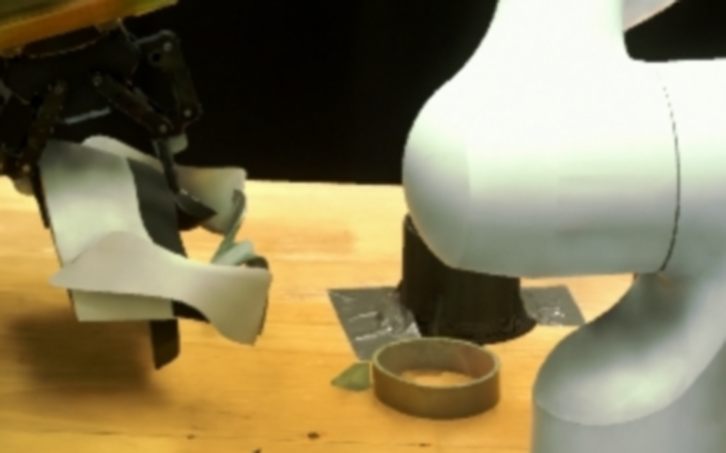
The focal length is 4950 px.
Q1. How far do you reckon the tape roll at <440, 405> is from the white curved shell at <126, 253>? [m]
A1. Around 0.2 m.

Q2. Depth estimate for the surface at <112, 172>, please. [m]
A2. Around 3.2 m.

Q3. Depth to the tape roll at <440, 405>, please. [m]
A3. Around 3.2 m.

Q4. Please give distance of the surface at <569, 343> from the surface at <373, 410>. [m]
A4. Around 0.6 m.

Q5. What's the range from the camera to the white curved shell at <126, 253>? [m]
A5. Around 3.1 m.

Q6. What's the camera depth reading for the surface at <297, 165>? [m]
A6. Around 3.8 m.

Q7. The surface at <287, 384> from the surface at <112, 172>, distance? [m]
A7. Around 0.2 m.

